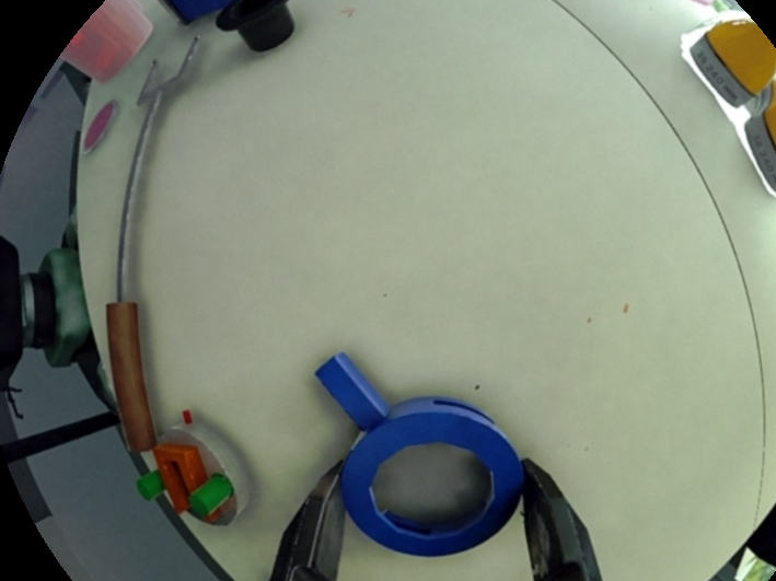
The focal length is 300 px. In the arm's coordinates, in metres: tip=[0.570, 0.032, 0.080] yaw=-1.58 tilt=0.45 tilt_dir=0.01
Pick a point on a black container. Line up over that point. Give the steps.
Black container: pixel (269, 32)
Spot straight below the gripper: (431, 464)
Error right in the image ≈ -0.091 m
Error up in the image ≈ 0.225 m
Image right, in the arm's axes = (cos(yaw), sin(yaw)) = (cos(-1.58), sin(-1.58)) = (-0.009, -1.000)
Image up, in the arm's axes = (-sin(yaw), cos(yaw)) = (1.000, -0.009)
Move = error right × image right + error up × image up = -0.091 × (-0.009, -1.000) + 0.225 × (1.000, -0.009) = (0.226, 0.089) m
Target = tip + move = (0.570, 0.032) + (0.226, 0.089) = (0.796, 0.121) m
Length of the move = √(0.226² + 0.089²) = 0.243 m
Lined up before moving (within 0.02 m)? 0.243 ≥ 0.02, so no
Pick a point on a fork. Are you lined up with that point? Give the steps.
Fork: pixel (124, 348)
Spot straight below the gripper: (431, 464)
Error right in the image ≈ -0.159 m
Error up in the image ≈ 0.046 m
Image right, in the arm's axes = (cos(yaw), sin(yaw)) = (cos(-1.58), sin(-1.58)) = (-0.009, -1.000)
Image up, in the arm's axes = (-sin(yaw), cos(yaw)) = (1.000, -0.009)
Move = error right × image right + error up × image up = -0.159 × (-0.009, -1.000) + 0.046 × (1.000, -0.009) = (0.047, 0.159) m
Target = tip + move = (0.570, 0.032) + (0.047, 0.159) = (0.617, 0.191) m
Length of the move = √(0.047² + 0.159²) = 0.166 m
Lined up (within 0.02 m)? 0.166 ≥ 0.02, so no
